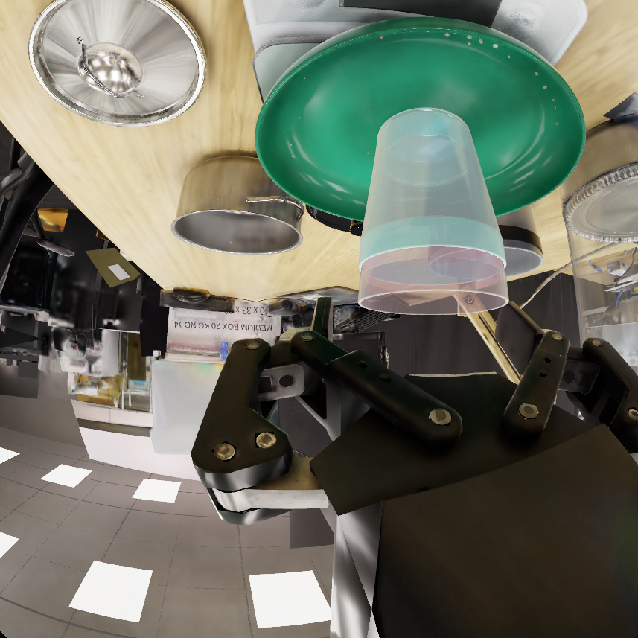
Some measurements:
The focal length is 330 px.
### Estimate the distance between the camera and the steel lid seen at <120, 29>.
96mm

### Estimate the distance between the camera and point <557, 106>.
107mm

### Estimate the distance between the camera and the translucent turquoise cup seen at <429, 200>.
124mm

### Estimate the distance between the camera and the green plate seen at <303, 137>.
175mm

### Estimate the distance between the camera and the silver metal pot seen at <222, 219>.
331mm

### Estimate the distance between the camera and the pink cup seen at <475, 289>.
116mm

